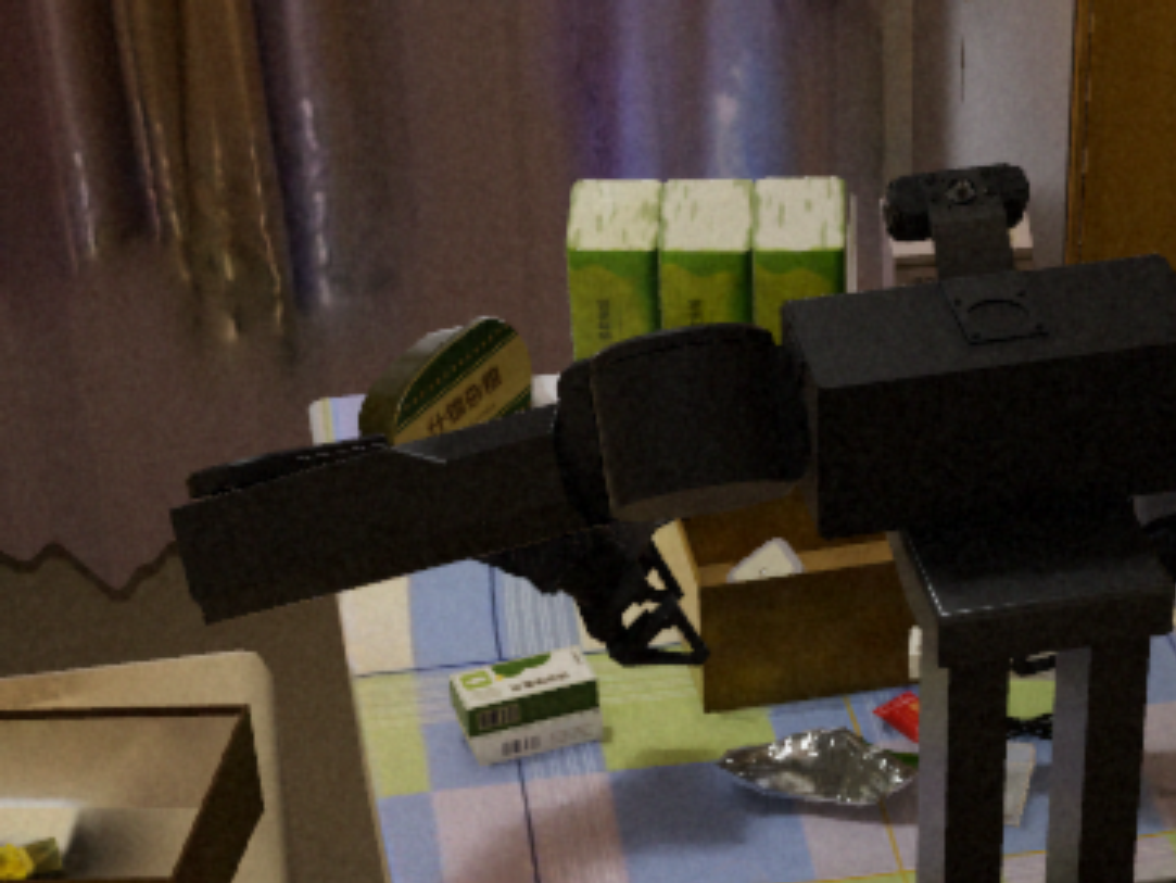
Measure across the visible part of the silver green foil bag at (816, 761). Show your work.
Actual size ~ 6.1 cm
Endpoints: (816, 727), (816, 800)
Size in the image = 800 - 727 = 73 px
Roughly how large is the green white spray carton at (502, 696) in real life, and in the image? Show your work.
Actual size ~ 12.1 cm
Endpoints: (453, 708), (593, 674)
Size in the image = sqrt((593 - 453)**2 + (708 - 674)**2) = 144 px
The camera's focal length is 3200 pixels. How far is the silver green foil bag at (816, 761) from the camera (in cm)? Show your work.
Depth = focal length * actual size / size in the image = 3200 * 6.1 / 73 = 267.4 cm
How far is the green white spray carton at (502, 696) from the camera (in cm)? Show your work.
Depth = focal length * actual size / size in the image = 3200 * 12.1 / 144 = 268.9 cm
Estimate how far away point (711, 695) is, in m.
2.73
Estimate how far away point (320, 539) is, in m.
2.15
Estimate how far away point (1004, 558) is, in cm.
203.8
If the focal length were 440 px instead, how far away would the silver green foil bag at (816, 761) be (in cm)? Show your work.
Depth = focal length * actual size / size in the image = 440 * 6.1 / 73 = 36.8 cm
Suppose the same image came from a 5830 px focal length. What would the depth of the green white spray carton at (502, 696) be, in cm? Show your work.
Depth = focal length * actual size / size in the image = 5830 * 12.1 / 144 = 489.9 cm
